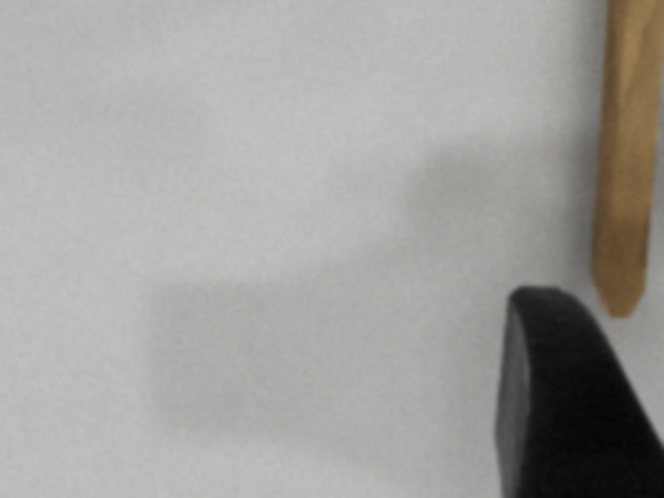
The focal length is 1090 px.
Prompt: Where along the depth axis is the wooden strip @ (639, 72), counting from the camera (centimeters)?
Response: 12.9

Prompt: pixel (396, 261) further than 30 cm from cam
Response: No.

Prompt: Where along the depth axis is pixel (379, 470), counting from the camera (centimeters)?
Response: 15.4

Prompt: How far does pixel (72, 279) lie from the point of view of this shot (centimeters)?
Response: 14.2

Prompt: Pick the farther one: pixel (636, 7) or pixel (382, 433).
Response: pixel (382, 433)

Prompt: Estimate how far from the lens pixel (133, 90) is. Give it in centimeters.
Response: 13.4

